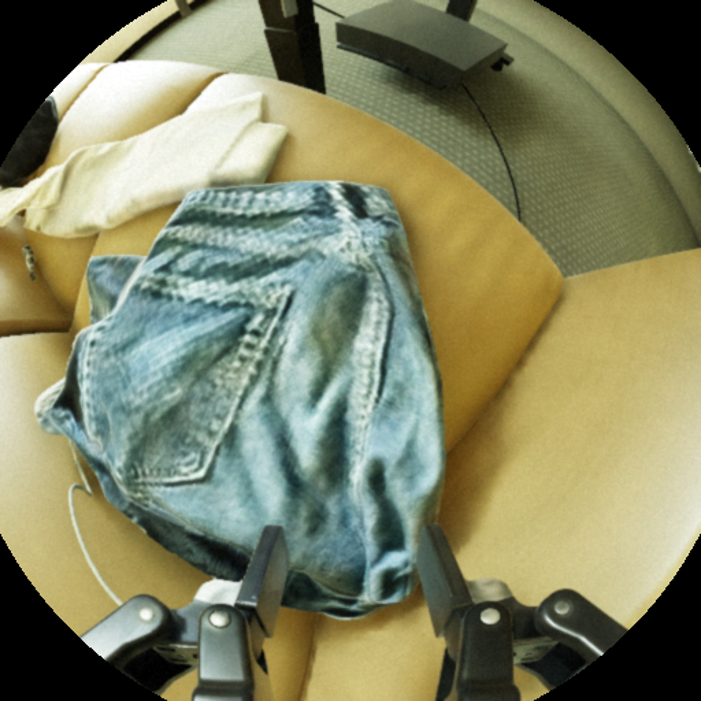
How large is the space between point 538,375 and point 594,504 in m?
0.155

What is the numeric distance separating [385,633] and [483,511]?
0.140 metres

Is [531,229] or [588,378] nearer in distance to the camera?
[588,378]

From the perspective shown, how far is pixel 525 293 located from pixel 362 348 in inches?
8.10

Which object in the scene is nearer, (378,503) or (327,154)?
(378,503)

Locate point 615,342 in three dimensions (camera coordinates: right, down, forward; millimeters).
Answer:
(214, -6, 146)

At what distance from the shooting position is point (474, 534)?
0.551 ft

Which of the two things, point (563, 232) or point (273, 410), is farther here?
point (563, 232)

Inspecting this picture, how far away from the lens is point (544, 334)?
0.256m

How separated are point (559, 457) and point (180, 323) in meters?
0.285

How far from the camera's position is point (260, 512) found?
13.4 centimetres

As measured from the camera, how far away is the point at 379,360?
0.160 m

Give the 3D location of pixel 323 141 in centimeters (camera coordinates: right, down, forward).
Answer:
(-2.7, -21.1, 21.8)

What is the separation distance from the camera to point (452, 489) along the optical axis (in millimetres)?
237

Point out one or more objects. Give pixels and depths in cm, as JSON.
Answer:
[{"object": "cream cloth", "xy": [162, 174], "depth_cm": 19.5}, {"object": "blue denim jeans", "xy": [271, 414], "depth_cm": 16.1}]

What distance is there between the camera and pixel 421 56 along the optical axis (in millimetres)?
439

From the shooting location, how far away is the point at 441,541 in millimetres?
68

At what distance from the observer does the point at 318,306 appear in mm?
168
